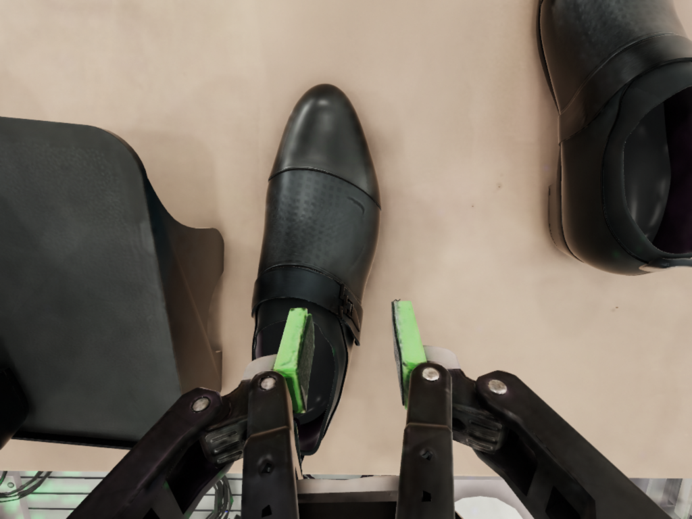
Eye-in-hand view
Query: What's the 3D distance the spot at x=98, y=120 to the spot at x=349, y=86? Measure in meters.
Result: 0.208 meters
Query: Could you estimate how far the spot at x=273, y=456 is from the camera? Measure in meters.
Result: 0.085 meters
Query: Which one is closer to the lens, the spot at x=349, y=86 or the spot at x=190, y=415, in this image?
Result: The spot at x=190, y=415
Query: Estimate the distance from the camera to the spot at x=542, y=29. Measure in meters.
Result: 0.258 meters
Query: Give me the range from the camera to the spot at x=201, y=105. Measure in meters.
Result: 0.289 meters
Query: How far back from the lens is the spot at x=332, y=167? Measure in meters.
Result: 0.259 meters
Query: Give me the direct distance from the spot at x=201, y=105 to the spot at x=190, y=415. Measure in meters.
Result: 0.262 meters
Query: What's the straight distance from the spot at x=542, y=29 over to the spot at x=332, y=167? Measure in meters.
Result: 0.182 meters
